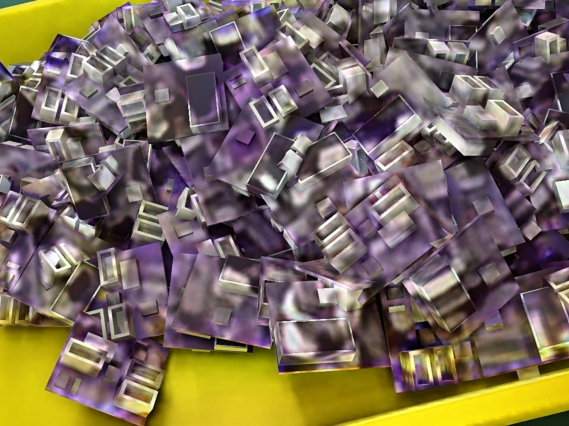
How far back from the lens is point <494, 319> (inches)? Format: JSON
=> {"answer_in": 7.8}
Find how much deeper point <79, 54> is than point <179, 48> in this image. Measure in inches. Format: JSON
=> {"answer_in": 1.6}
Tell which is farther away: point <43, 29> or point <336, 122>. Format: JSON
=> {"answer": "point <43, 29>"}
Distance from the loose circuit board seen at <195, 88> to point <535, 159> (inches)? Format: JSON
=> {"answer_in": 4.2}
